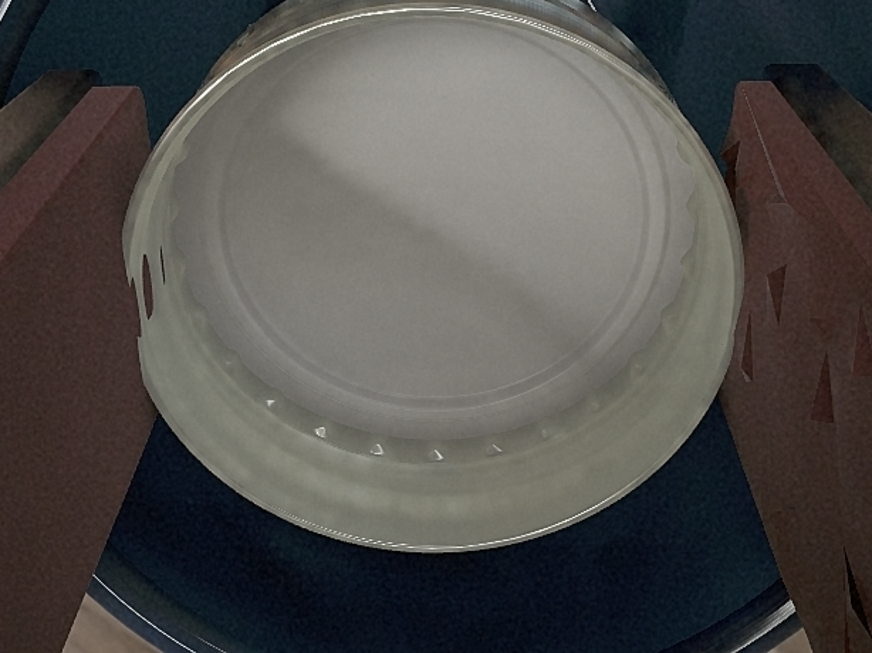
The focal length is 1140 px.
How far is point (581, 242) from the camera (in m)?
0.083
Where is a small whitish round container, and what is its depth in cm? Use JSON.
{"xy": [511, 295], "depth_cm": 8.5}
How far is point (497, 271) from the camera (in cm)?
8.4
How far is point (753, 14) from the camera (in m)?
0.118
